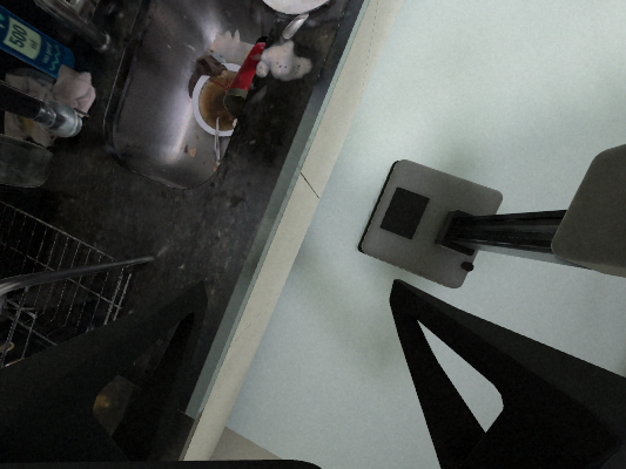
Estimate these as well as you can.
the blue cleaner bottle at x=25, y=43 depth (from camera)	40.4 centimeters
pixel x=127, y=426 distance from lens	7.5 centimeters
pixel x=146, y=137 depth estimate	59.2 centimeters
